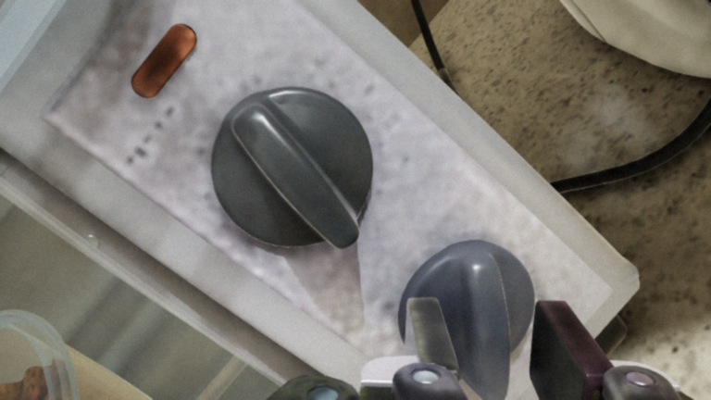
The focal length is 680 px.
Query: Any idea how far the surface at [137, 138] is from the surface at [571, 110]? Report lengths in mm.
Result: About 232 mm.
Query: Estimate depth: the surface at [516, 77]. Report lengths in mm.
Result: The surface at [516, 77] sits about 376 mm away.
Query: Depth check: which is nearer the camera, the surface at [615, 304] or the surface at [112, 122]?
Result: The closer one is the surface at [112, 122].
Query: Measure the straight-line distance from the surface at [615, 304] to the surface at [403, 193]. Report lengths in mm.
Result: Straight line: 79 mm.
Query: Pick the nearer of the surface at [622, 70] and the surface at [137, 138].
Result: It looks like the surface at [137, 138] is nearer.
